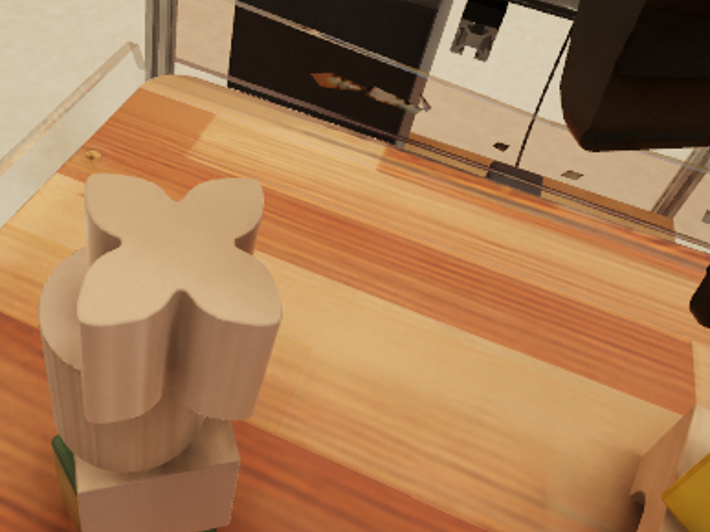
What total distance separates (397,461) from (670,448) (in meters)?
0.069

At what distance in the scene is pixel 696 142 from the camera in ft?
0.364

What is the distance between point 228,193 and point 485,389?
15.0cm

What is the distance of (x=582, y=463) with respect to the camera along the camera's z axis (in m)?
0.219

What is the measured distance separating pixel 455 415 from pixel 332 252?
0.219ft

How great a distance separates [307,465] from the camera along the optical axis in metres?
0.199

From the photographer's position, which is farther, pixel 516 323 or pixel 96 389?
pixel 516 323

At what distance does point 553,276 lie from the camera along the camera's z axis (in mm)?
265

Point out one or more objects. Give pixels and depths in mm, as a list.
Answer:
- plain wooden cube (120, 510): 132 mm
- grooved wooden block (199, 340): 89 mm

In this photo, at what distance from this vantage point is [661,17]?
3.52 inches

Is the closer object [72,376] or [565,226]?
[72,376]

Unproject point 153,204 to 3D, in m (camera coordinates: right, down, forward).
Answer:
(-0.027, -0.008, 0.092)

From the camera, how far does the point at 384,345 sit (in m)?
0.229

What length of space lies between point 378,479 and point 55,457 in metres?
0.085

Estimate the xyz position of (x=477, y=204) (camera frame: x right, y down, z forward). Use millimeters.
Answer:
(46, -25, 282)

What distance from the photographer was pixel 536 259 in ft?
0.883

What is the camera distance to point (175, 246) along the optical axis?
0.290 ft
